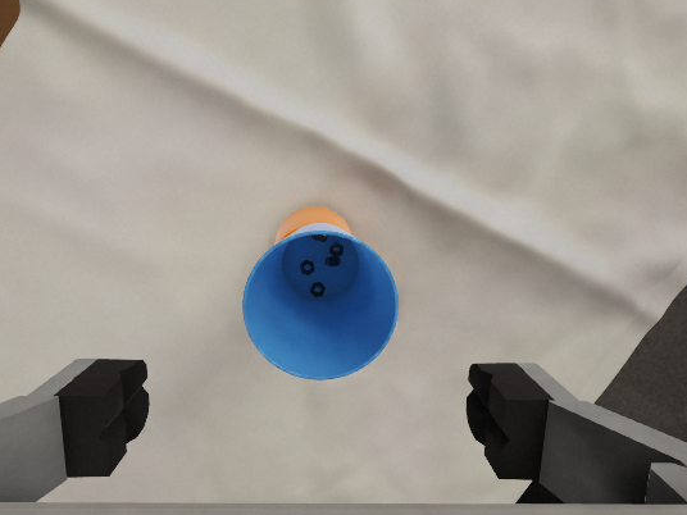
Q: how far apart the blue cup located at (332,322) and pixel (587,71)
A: About 0.279 m.
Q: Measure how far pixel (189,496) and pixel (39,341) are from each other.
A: About 0.198 m.
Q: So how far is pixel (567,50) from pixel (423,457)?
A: About 0.368 m.
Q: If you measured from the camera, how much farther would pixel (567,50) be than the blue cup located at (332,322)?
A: About 0.078 m.
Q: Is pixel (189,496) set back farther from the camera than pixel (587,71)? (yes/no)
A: Yes.
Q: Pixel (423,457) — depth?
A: About 0.357 m.
